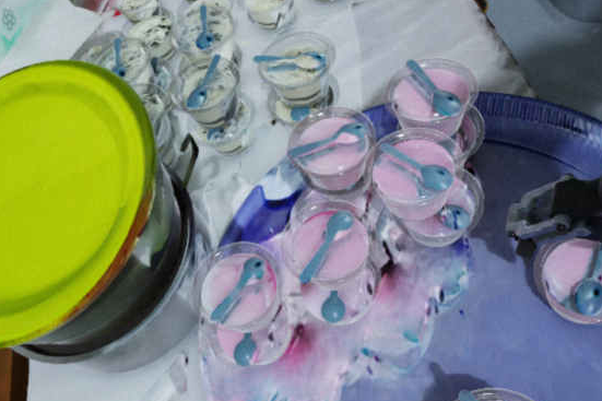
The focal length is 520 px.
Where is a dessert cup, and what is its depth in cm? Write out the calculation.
Location: (214, 105)
Opposite edges: (203, 58), (203, 128)
Span in pixels = 128 - 58 = 70 px
Actual span ≈ 7.6 cm
Distance = focal length * actual span / span in pixels = 520 * 7.6 / 70 = 56.5 cm
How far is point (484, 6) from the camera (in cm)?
84.2
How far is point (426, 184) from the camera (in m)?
0.41
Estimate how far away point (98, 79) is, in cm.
42.8
